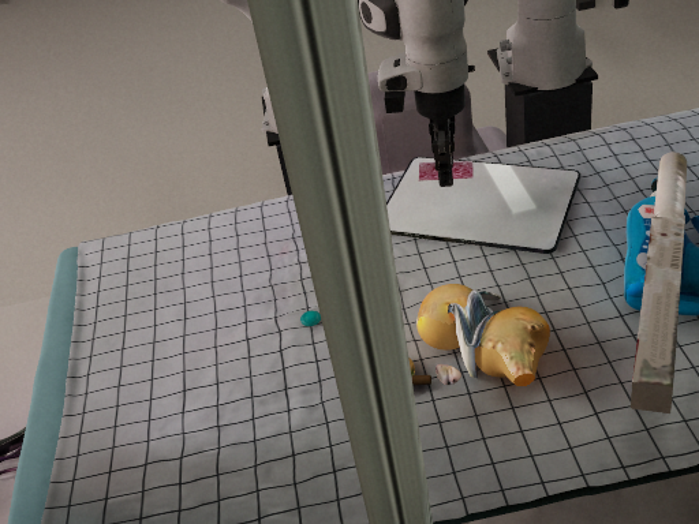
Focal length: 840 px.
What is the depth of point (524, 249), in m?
1.295
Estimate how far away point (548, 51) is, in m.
1.631
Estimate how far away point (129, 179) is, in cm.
290.9
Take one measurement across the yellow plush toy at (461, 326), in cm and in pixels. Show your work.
Actual span: about 17.5 cm
Edges: (419, 311), (540, 356)
Span in pixels = sqrt((540 - 419)^2 + (356 - 311)^2) = 129 px
